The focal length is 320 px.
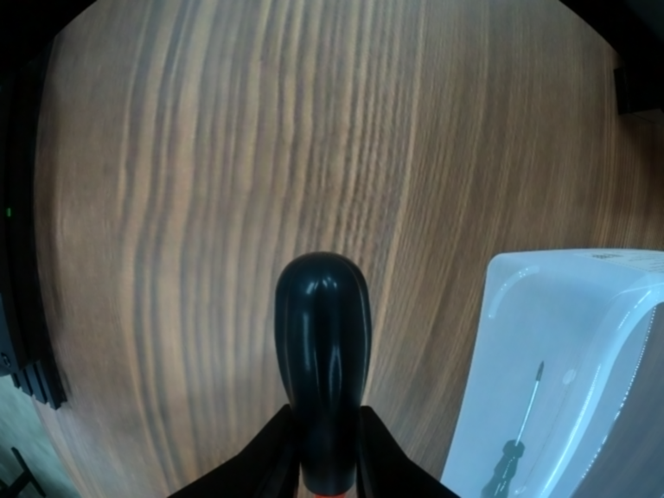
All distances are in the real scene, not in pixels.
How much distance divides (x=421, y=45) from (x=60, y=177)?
0.709ft

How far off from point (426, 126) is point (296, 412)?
0.128 metres

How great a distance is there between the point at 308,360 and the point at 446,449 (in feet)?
0.578

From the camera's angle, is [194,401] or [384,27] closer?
[384,27]

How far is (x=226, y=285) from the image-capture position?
0.156 meters

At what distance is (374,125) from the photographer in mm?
139

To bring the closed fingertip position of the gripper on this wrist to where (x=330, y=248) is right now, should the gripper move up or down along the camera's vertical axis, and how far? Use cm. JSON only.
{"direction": "up", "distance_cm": 5.2}

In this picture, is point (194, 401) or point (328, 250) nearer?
point (328, 250)

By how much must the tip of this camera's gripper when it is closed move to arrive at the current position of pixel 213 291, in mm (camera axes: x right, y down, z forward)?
(-59, -30, 68)

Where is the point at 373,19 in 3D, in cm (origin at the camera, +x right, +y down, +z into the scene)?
(2.0, -11.0, 12.8)

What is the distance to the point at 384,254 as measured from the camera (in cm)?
15.1

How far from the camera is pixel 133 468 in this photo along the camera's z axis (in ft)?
0.633

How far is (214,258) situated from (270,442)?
0.358 feet

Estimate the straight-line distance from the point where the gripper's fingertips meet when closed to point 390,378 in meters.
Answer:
0.084

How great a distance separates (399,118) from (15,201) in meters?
0.228

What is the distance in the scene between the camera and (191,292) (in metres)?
0.158

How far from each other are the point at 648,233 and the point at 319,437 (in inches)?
9.15

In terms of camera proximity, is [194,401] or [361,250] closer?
[361,250]

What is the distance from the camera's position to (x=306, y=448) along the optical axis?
0.075 metres

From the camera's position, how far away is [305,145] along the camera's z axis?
5.58 inches

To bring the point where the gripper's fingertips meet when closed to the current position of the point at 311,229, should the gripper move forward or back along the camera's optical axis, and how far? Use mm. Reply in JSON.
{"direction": "forward", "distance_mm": 60}

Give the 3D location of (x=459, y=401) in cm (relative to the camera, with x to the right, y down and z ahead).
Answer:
(7.5, 9.0, 16.7)

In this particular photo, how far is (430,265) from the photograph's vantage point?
151 mm

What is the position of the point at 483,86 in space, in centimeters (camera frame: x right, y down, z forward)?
(7.4, -8.0, 13.3)

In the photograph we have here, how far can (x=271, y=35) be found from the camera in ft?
0.430
